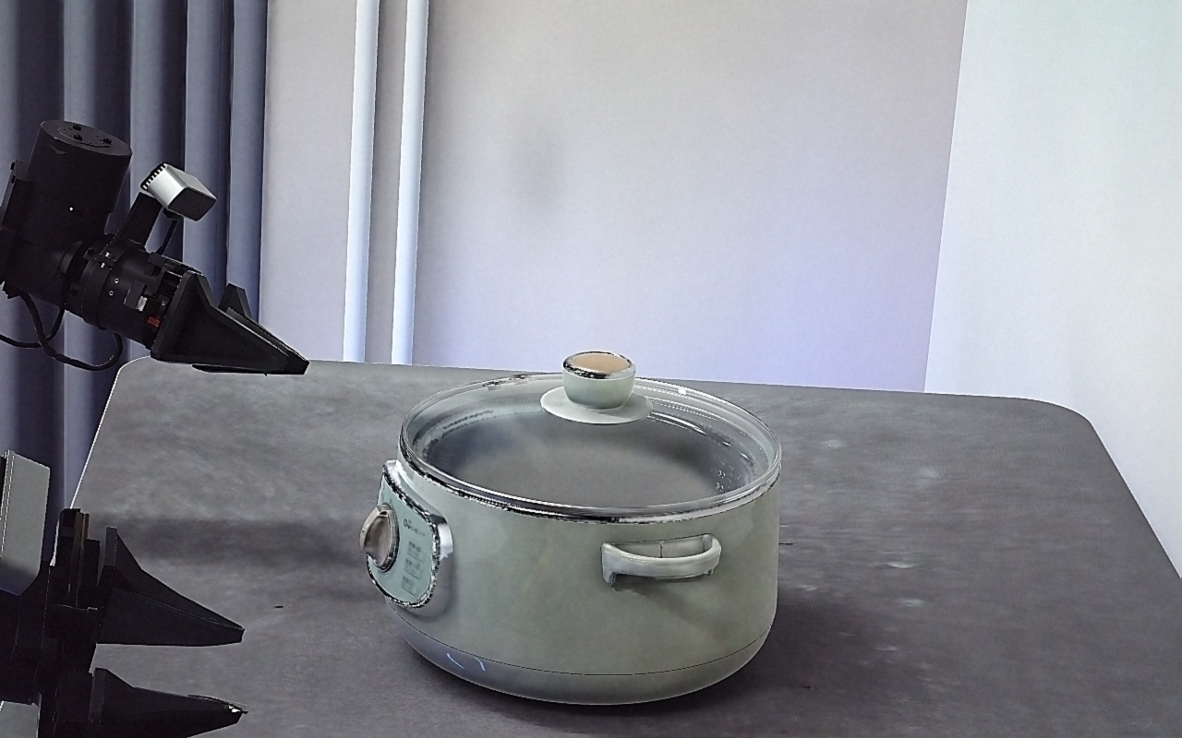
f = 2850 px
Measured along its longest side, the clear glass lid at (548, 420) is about 0.2 m.
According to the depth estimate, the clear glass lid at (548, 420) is 1.7 m from the camera.
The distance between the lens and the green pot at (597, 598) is 1.7 m.
